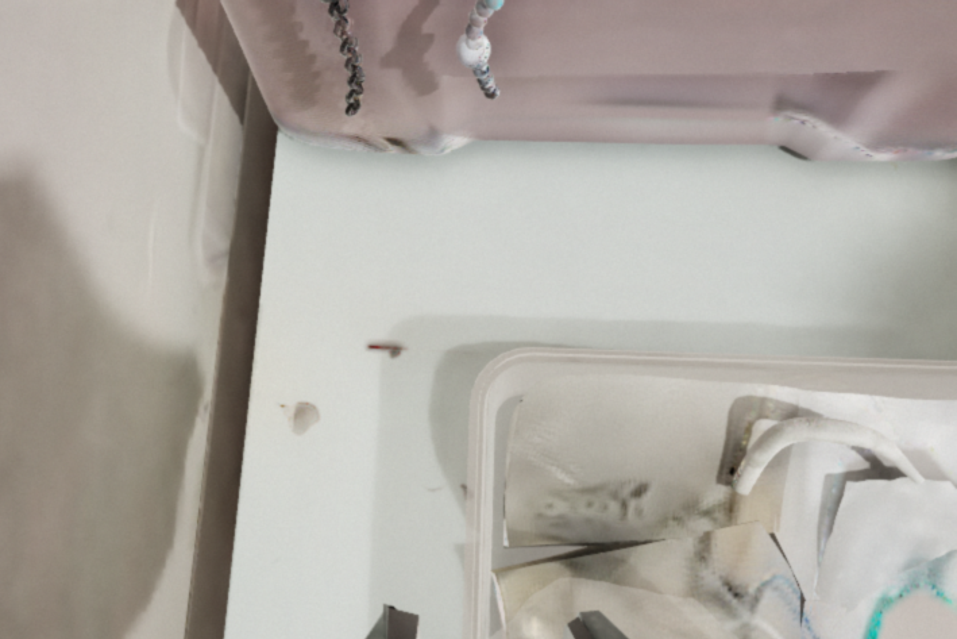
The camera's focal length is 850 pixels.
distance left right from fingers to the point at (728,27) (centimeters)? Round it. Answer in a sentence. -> For the fingers to line up with the point at (728,27), the hand should shift 5 cm to the right.
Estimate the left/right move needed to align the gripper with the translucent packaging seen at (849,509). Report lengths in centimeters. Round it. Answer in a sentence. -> In the left-right direction, the translucent packaging seen at (849,509) is displaced from the claw by 9 cm to the right.
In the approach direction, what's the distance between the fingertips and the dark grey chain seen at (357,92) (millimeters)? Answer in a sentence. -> Along where the gripper points, the separation between its tips and the dark grey chain seen at (357,92) is 117 mm.
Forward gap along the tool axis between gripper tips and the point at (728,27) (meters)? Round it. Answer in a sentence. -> The forward distance from the fingertips along the gripper's pointing direction to the point at (728,27) is 0.11 m.
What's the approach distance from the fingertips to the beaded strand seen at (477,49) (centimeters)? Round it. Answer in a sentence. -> Projected onto the approach axis, the distance from the fingertips to the beaded strand seen at (477,49) comes to 10 cm.
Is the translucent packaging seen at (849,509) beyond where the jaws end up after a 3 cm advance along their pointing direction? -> Yes
